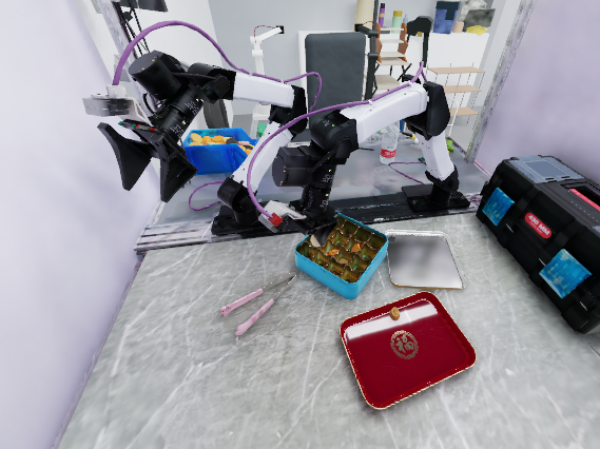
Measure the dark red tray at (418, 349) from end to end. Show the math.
Real size: about 24.0 cm
Opposite edges: (352, 369), (455, 323)
Size in the image = sqrt((455 - 352)^2 + (369 - 323)^2) = 113 px
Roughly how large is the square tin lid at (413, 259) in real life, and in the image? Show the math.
Real size: about 18.8 cm
Opposite edges: (387, 259), (457, 259)
Size in the image = 457 - 387 = 70 px
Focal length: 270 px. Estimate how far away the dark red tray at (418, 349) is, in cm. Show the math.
Depth = focal length * real size / size in the image = 270 * 24.0 / 113 = 57.3 cm
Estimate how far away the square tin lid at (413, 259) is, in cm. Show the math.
Depth = focal length * real size / size in the image = 270 * 18.8 / 70 = 72.5 cm
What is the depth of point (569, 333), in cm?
58.7
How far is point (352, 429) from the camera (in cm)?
45.4
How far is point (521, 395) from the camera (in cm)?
49.7
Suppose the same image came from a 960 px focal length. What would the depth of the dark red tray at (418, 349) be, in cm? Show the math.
Depth = focal length * real size / size in the image = 960 * 24.0 / 113 = 203.9 cm
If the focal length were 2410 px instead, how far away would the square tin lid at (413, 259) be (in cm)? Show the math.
Depth = focal length * real size / size in the image = 2410 * 18.8 / 70 = 647.3 cm
